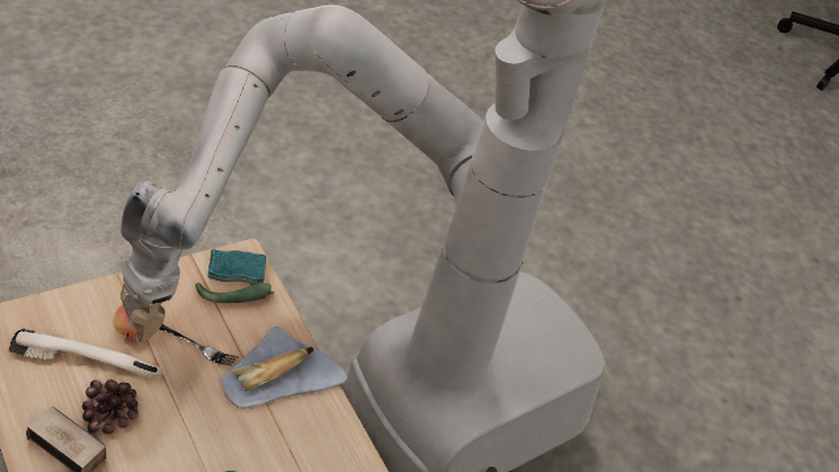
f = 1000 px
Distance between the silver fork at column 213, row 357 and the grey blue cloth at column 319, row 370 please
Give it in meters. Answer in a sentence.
The estimated distance from the grey blue cloth at column 319, row 370 to the silver fork at column 213, row 357 is 0.20 m.
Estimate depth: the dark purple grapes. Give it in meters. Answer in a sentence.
Relative to the camera, the dark purple grapes sits at a depth of 1.77 m.
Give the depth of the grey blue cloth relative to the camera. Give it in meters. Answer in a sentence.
From where the picture was taken, the grey blue cloth is about 1.92 m away.
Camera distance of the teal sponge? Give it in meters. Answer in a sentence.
The range from the camera to the teal sponge is 2.05 m.
